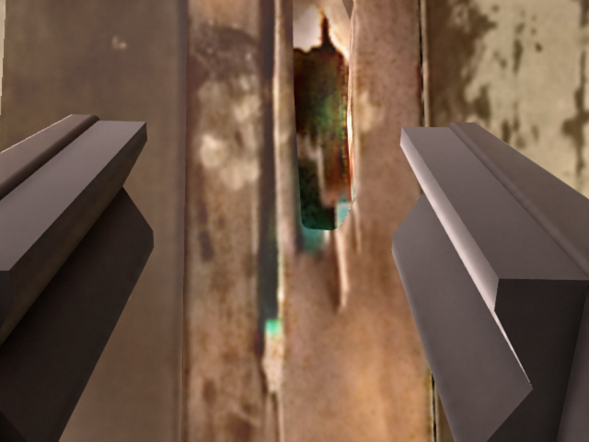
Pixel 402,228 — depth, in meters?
Along the camera's viewing axis, pixel 402,228 is 0.108 m out.

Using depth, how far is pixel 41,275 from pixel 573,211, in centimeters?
In the real scene, pixel 41,275 and pixel 573,211 are separated by 5.3 cm, point to point.

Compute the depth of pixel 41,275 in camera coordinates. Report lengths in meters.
From the lens, pixel 41,275 is about 0.064 m away.

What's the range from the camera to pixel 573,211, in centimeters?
The range from the camera to pixel 573,211 is 6.7 cm.

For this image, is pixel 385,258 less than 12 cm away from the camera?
no

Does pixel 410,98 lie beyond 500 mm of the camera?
no

